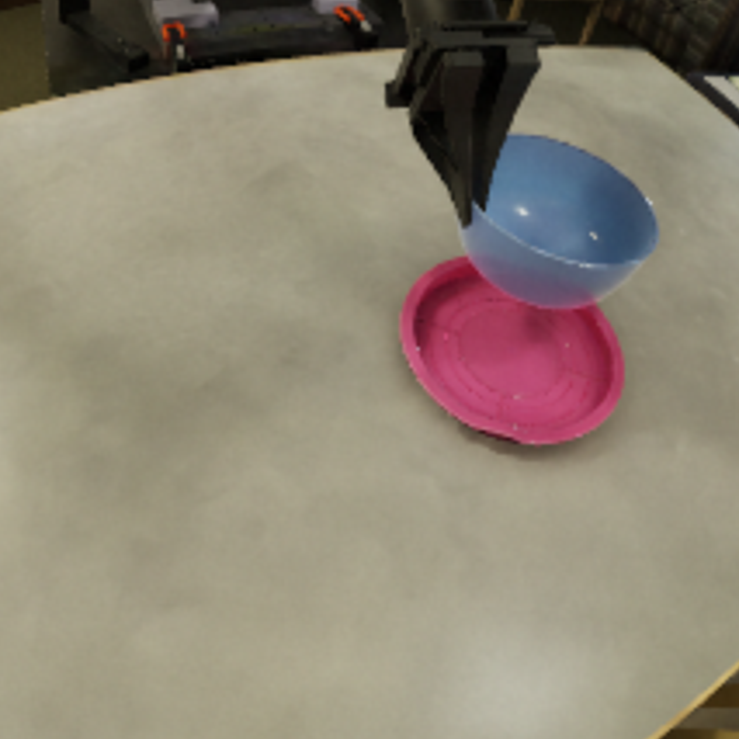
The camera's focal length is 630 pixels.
Of the spot at pixel 709,525 and the spot at pixel 390,140, which has the smaller depth? The spot at pixel 709,525.
distance camera the blue bowl located at 546,192
Answer in cm. Approximately 47.6 centimeters.
Which is further into the scene, the spot at pixel 50,164 or the spot at pixel 223,348? The spot at pixel 50,164.
What's the camera depth reading for the spot at pixel 369,372, in cm? Approximately 43.7 centimeters.
Not the pixel distance, the real one: how far is the spot at pixel 50,164 from the blue bowl located at 546,192, in cm? Approximately 44.6 centimeters.
